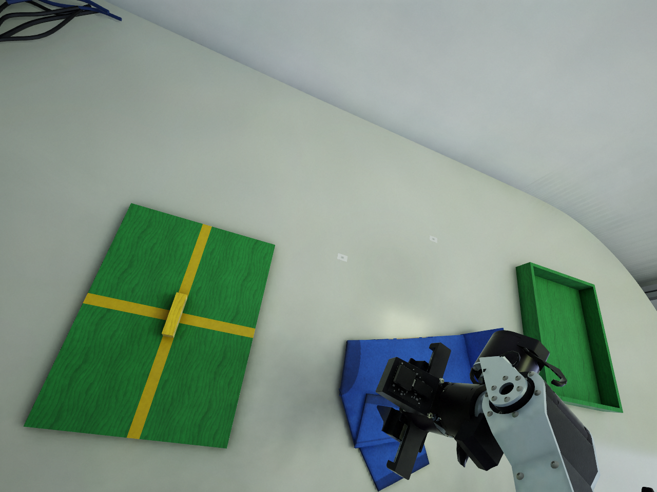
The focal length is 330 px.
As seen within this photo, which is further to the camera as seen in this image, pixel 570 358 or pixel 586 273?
pixel 586 273

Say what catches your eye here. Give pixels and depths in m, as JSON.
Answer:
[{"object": "lid", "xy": [175, 370], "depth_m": 0.433}]

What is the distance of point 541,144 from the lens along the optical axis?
755 millimetres

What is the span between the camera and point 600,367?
2.421 feet

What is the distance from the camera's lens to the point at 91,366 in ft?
1.322

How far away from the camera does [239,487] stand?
0.430 m

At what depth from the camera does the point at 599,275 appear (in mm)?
894

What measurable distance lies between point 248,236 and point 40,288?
0.932 ft

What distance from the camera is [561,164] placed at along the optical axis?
79.7cm

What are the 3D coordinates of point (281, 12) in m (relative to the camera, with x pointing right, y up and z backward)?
(-0.085, 0.426, -0.594)

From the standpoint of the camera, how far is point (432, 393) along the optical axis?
367mm

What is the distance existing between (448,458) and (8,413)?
2.026 ft

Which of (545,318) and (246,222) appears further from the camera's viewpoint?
(545,318)

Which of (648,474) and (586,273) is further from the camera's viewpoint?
(586,273)

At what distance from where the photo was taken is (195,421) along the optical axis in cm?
42.2

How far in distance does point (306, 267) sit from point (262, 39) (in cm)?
46.1

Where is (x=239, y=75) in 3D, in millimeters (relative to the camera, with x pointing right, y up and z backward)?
(-185, 356, -683)

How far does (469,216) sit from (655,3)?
1.452 feet
